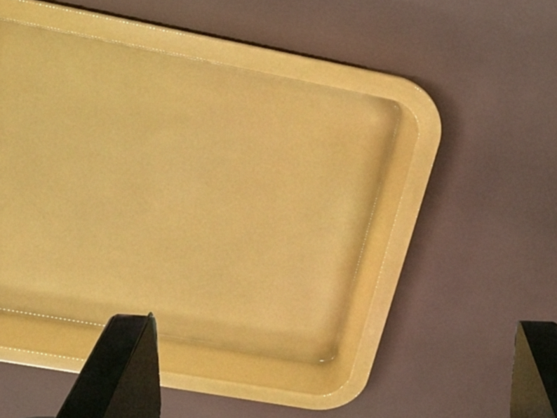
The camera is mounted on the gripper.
Point (401, 229) lies to the gripper's right.
Relative to the jaws, the side-to-side position of point (175, 145) is 116 mm to the left.
